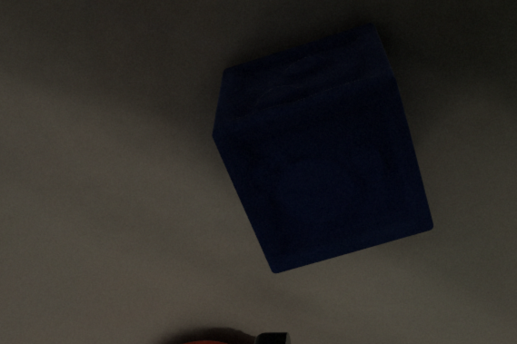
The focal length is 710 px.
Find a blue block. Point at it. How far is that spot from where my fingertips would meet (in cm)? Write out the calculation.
Where the fingertips would meet: at (473, 341), depth ≈ 16.7 cm
Blue block: at (310, 176), depth ≈ 21.0 cm
Forward = object depth - fingertip depth = 21.0 - 16.7 = 4.3 cm
Right of the fingertips ≈ -3.9 cm
Down from the fingertips ≈ -4.1 cm
Distance = sqrt(forward^2 + right^2 + down^2) = sqrt(4.3^2 + (-3.9)^2 + (-4.1)^2) = 7.1 cm
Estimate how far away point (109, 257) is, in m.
0.288
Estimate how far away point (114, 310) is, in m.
0.303
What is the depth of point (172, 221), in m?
0.280
